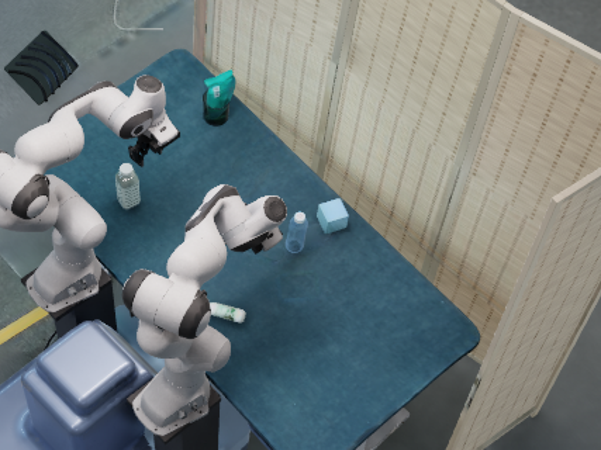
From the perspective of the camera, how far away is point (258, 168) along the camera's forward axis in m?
4.08

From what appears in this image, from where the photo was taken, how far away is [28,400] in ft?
12.38

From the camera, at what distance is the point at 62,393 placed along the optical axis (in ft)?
11.89

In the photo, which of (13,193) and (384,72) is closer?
(13,193)

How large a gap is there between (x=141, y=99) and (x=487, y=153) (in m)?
1.00

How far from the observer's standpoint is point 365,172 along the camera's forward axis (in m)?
4.22

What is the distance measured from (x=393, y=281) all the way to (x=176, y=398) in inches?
30.79

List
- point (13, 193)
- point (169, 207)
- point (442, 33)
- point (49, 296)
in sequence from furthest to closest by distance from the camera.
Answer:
point (169, 207), point (49, 296), point (442, 33), point (13, 193)

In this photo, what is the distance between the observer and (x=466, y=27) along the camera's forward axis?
11.115 feet

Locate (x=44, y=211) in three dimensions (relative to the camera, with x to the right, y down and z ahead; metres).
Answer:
(-0.664, -0.035, 3.345)

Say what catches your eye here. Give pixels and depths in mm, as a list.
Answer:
- green packet (221, 94): 4043 mm
- white tube (235, 315): 3752 mm
- light blue block (334, 215): 3920 mm
- tall clear water bottle (297, 245): 3878 mm

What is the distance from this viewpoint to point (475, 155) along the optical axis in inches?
146.86

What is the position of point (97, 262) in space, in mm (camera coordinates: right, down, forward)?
(-597, 110, 3800)

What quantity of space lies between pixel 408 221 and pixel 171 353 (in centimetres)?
133.6

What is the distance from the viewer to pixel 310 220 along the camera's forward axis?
398.6 cm

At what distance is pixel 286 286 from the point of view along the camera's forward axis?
3.86 m

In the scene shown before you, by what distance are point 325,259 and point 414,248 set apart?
50.0 cm

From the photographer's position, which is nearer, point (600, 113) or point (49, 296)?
point (600, 113)
